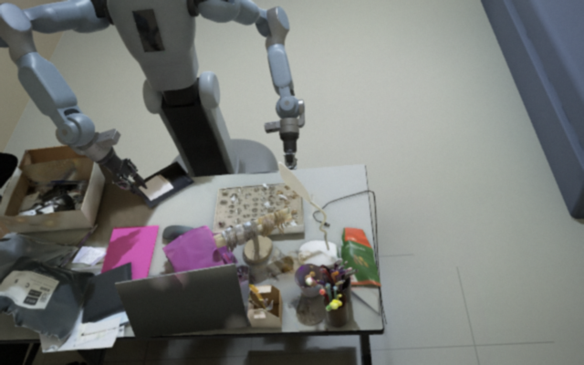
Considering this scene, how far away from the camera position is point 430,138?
2.996m

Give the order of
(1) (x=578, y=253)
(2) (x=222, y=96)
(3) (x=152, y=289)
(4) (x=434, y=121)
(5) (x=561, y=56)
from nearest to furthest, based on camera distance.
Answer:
1. (3) (x=152, y=289)
2. (1) (x=578, y=253)
3. (5) (x=561, y=56)
4. (4) (x=434, y=121)
5. (2) (x=222, y=96)

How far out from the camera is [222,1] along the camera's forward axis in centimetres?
180.8

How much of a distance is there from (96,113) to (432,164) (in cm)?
208.2

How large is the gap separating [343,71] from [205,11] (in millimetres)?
1775

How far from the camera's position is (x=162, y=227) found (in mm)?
1832

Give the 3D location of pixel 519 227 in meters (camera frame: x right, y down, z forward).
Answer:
(1.042, 0.207, 2.545)

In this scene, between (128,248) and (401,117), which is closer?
(128,248)

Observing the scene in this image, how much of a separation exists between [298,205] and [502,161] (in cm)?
148.2

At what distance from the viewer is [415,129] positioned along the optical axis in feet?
10.027

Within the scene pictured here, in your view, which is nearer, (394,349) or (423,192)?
(394,349)

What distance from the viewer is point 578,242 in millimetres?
2457

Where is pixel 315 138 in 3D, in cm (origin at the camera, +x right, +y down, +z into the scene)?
(13.0, -24.7, 310.4)

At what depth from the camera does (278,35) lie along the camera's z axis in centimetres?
209.6

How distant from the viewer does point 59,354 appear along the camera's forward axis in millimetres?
2395

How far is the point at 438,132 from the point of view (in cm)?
301.6

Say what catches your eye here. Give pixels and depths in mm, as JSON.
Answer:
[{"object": "dark grey shipping bag", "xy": [46, 301], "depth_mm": 1606}, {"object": "white desk lamp", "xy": [322, 251], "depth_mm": 1674}, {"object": "small brown open box", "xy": [260, 316], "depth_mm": 1466}, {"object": "grey open laptop", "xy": [229, 292], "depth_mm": 1476}, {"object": "open cardboard box", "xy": [23, 179], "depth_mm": 1995}, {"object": "black pen cup", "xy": [340, 285], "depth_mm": 1543}]

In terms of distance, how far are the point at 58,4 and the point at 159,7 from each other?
30.8 cm
